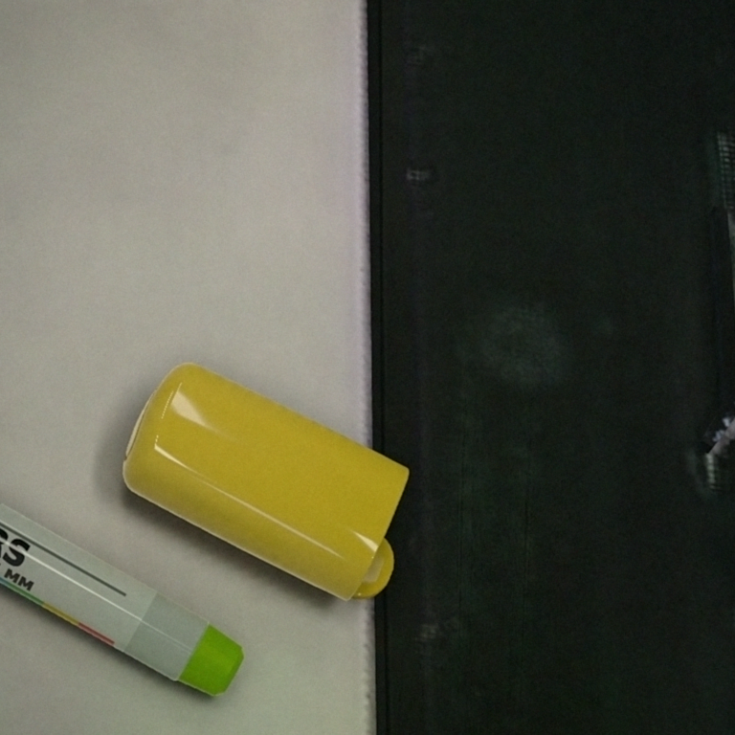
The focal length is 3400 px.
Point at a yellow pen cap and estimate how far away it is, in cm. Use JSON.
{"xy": [324, 522], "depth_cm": 51.5}
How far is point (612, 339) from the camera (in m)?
0.57
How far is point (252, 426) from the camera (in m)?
0.52
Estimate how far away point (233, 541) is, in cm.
51.9
